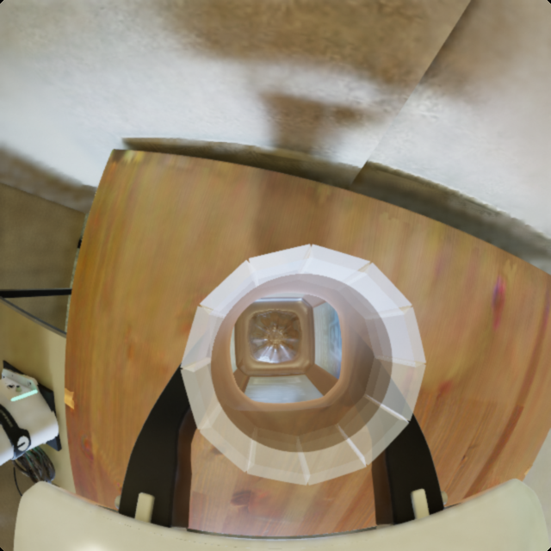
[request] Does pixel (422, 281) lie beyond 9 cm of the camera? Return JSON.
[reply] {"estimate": true}
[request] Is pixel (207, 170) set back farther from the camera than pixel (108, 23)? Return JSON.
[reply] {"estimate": true}
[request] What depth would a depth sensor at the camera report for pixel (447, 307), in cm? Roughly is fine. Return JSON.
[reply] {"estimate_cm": 23}
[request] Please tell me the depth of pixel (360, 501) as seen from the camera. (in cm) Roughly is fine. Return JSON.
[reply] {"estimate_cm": 23}
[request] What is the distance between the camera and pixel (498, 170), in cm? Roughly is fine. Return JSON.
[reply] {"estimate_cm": 18}
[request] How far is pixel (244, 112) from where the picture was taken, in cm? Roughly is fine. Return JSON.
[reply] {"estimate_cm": 19}
